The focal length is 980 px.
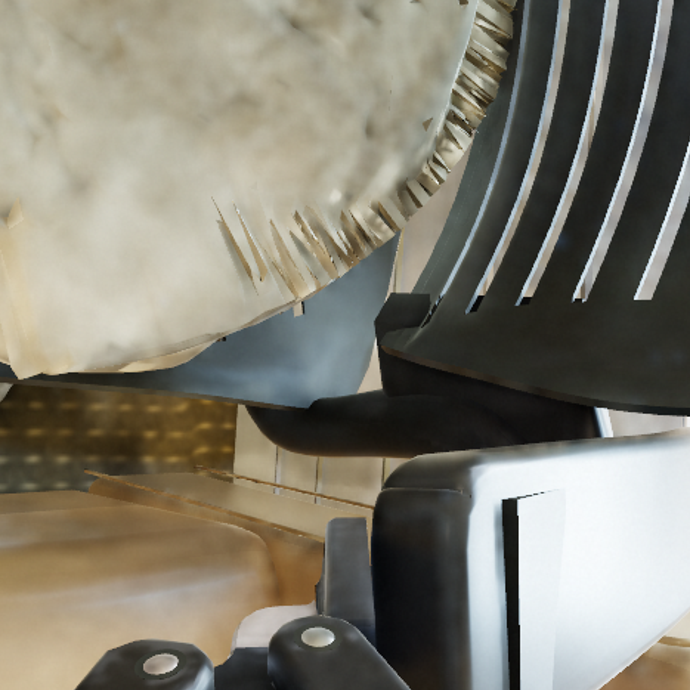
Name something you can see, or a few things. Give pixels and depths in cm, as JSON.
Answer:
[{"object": "black chair", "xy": [535, 607], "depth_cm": 16.6}]

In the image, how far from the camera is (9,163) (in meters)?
0.336

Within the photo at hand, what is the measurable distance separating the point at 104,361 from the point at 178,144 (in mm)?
86

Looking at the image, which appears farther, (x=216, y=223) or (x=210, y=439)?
(x=210, y=439)

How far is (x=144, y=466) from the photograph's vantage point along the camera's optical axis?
0.913 metres

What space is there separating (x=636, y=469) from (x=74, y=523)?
0.445m

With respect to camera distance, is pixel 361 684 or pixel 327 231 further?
pixel 327 231

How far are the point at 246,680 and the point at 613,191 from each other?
292mm

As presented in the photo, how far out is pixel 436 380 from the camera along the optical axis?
1.284ft

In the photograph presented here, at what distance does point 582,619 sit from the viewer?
18.7 centimetres

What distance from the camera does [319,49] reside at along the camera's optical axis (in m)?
0.389

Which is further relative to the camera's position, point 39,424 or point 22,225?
point 39,424

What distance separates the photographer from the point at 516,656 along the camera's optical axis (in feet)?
0.522

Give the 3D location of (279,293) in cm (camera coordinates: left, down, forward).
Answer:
(2.5, -2.0, 38.2)

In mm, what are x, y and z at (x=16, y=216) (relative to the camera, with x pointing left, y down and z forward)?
(111, -43, 339)

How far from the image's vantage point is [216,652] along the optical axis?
0.537 meters

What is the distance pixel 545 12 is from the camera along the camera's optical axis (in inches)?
17.55

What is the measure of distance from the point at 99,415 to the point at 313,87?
0.568 metres
